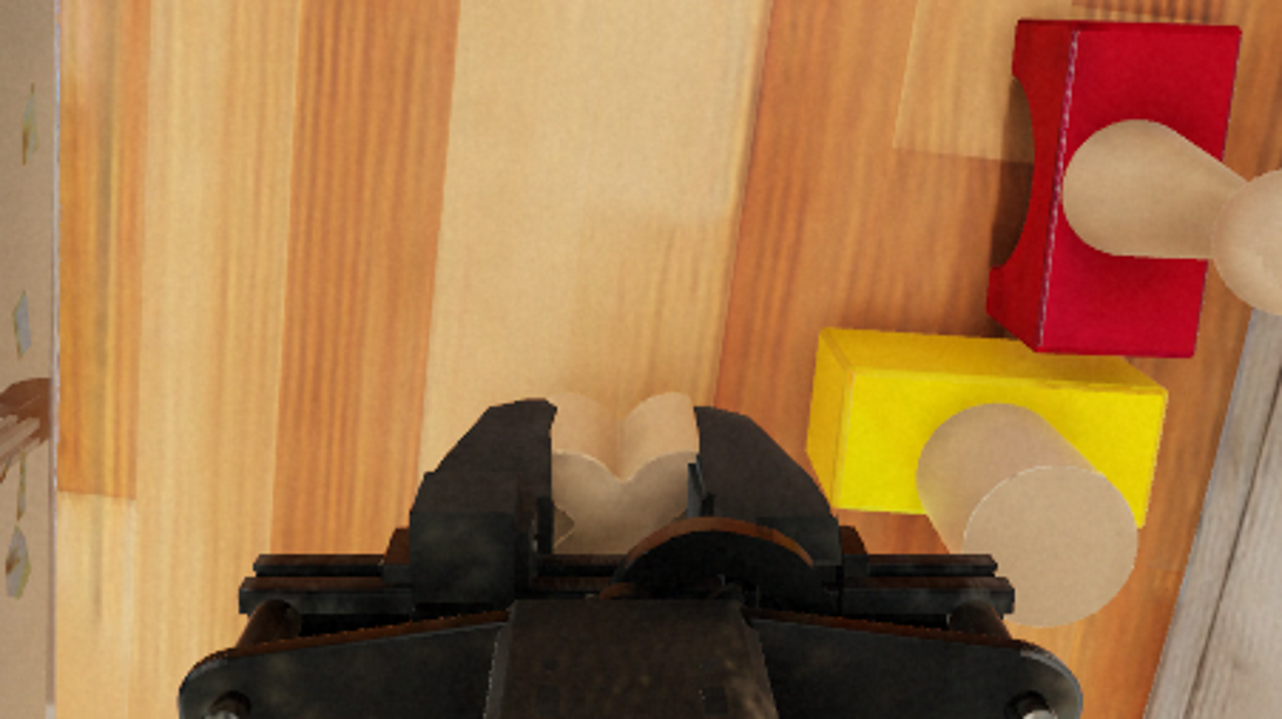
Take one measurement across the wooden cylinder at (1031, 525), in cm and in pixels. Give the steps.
Actual size ≈ 4.0 cm
Endpoints: (935, 429), (1108, 602)
Size in the image = √((1108 − 935)² + (602 − 429)²) = 245 px
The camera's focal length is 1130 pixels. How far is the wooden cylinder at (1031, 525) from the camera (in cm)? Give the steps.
Depth = focal length × actual size / size in the image = 1130 × 4.0 / 245 = 18.4 cm
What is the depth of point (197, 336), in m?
0.240
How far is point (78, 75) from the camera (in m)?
0.228
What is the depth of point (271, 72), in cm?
22.8
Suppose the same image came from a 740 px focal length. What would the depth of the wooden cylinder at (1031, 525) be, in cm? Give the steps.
Depth = focal length × actual size / size in the image = 740 × 4.0 / 245 = 12.1 cm
